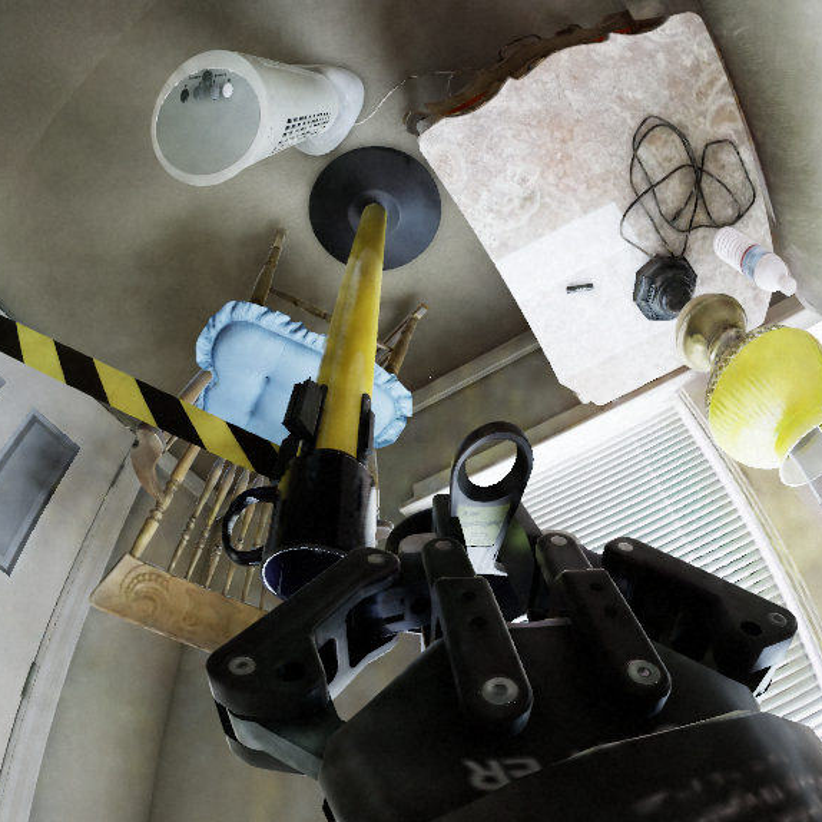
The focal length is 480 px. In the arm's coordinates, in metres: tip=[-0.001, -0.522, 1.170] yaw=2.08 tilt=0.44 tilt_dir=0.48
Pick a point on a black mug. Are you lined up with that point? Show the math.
Black mug: at (345, 494)
Spot straight below the gripper: (399, 147)
Error right in the image ≈ -0.061 m
Error up in the image ≈ -0.119 m
Image right, in the arm's axes = (cos(yaw), sin(yaw)) = (cos(2.08), sin(2.08)) = (-0.487, 0.873)
Image up, in the arm's axes = (-sin(yaw), cos(yaw)) = (-0.873, -0.487)
Move = error right × image right + error up × image up = -0.061 × (-0.487, 0.873) + (-0.119) × (-0.873, -0.487) = (0.134, 0.005) m
New position = tip + move = (-0.001, -0.522) + (0.134, 0.005) = (0.133, -0.517) m
Length of the move = √(0.134² + 0.005²) = 0.134 m
Lined up (within 0.02 m)? 0.134 ≥ 0.02, so no
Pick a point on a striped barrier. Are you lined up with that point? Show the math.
Striped barrier: at (239, 446)
Spot straight below the gripper: (399, 147)
Error right in the image ≈ -0.170 m
Error up in the image ≈ -0.155 m
Image right, in the arm's axes = (cos(yaw), sin(yaw)) = (cos(2.08), sin(2.08)) = (-0.487, 0.873)
Image up, in the arm's axes = (-sin(yaw), cos(yaw)) = (-0.873, -0.487)
Move = error right × image right + error up × image up = -0.170 × (-0.487, 0.873) + (-0.155) × (-0.873, -0.487) = (0.218, -0.073) m
New position = tip + move = (-0.001, -0.522) + (0.218, -0.073) = (0.217, -0.595) m
Length of the move = √(0.218² + (-0.073)²) = 0.230 m
Lined up (within 0.02 m)? 0.230 ≥ 0.02, so no
